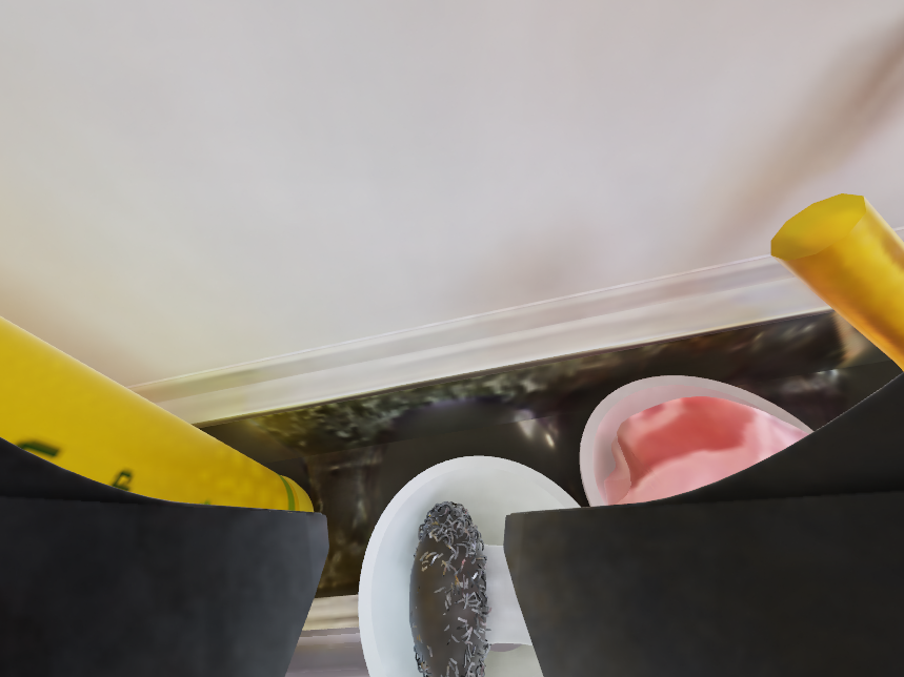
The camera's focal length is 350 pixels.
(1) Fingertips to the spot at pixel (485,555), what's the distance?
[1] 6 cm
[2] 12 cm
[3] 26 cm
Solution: 1
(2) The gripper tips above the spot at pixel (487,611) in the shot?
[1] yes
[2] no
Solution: 1
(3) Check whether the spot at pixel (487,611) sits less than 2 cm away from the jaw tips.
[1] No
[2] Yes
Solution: 1
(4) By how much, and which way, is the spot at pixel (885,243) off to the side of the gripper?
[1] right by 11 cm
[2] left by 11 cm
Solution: 1
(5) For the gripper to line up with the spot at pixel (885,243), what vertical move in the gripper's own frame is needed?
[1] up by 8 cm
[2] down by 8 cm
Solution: 1
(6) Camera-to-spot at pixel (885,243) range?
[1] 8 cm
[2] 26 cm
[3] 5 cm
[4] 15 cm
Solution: 1
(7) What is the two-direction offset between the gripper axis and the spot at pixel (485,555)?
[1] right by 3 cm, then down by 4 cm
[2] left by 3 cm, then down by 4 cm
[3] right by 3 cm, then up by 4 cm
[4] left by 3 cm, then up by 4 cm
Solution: 1
